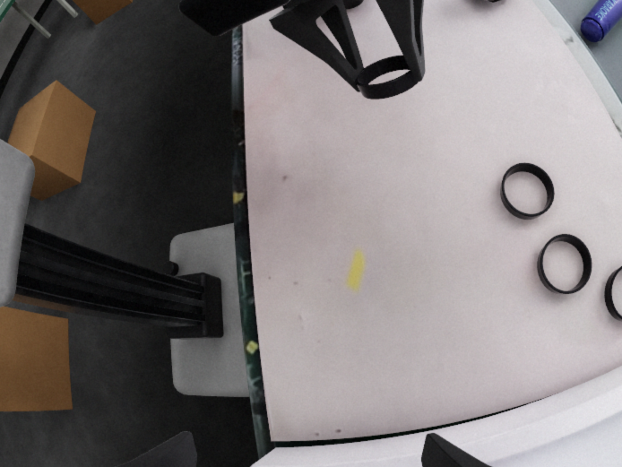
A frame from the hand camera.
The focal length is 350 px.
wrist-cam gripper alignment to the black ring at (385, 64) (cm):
5.2 right, 17.0 up
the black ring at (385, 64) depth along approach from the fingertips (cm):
14.9
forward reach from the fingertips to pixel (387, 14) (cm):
8.0
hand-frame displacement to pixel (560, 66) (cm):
24.0 right, 20.1 up, 18.5 forward
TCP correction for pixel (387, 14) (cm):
4.0 right, 17.6 up
